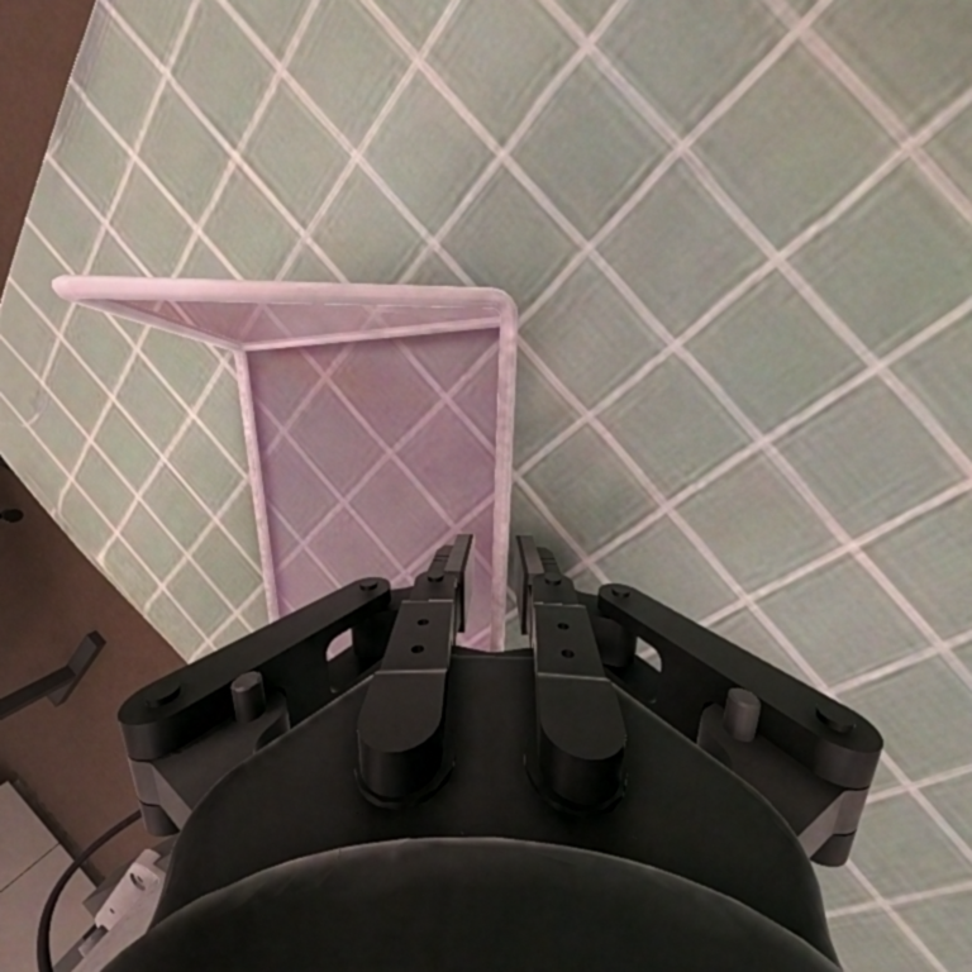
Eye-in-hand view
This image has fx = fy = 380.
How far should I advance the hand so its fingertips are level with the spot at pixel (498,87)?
About 2.2 cm
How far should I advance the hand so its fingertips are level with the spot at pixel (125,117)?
About 6.8 cm
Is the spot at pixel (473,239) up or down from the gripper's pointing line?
Up
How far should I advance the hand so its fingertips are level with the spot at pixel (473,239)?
About 2.4 cm
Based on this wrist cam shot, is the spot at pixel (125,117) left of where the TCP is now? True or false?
True
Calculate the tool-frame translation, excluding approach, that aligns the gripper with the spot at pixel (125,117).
Left 17.4 cm / up 19.2 cm
